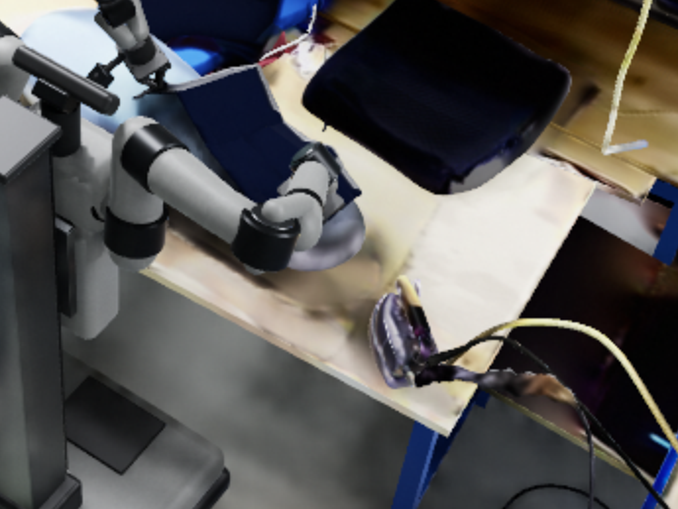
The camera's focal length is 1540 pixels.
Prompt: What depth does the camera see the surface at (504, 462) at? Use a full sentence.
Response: The surface at (504, 462) has a depth from the camera of 3.39 m.

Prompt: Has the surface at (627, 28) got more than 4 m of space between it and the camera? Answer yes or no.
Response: no

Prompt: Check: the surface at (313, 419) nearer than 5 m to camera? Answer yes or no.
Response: yes

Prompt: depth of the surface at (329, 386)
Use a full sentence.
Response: Measured from the camera, the surface at (329, 386) is 3.47 m away.

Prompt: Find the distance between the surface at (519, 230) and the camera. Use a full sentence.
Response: The surface at (519, 230) is at a depth of 2.86 m.

